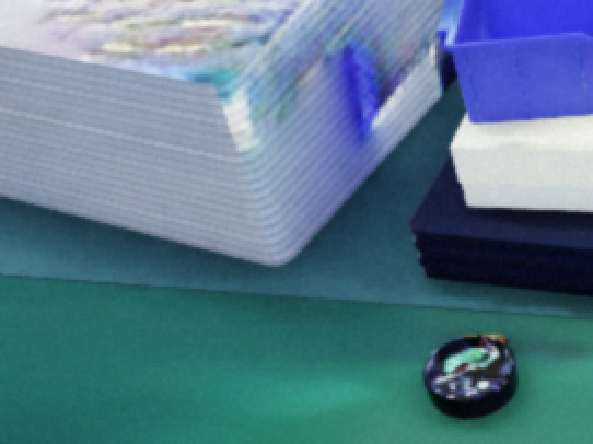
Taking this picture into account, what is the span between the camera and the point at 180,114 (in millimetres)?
1063

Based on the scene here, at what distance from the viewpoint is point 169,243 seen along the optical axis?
1.18 meters

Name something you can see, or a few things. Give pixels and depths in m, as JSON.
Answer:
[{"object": "blue bin", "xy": [528, 60], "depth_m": 0.986}]

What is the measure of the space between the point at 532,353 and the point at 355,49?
0.27 meters

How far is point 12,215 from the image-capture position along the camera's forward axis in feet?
4.12

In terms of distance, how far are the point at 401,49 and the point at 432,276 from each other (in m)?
0.20

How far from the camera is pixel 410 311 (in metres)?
1.05

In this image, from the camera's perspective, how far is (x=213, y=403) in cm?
103.1

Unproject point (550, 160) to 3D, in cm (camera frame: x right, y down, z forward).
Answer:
(15.8, -3.8, 99.2)

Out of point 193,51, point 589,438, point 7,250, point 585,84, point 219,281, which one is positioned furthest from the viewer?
point 7,250

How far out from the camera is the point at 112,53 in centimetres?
108.1

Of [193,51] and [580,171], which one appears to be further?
[193,51]

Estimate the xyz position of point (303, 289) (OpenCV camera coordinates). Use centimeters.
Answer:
(0.5, 4.6, 109.4)

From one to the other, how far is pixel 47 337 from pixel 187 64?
0.22 metres

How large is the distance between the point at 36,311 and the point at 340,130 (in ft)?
0.82

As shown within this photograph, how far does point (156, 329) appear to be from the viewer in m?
1.10

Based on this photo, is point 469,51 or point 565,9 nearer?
point 469,51

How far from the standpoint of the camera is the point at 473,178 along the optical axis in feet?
3.36
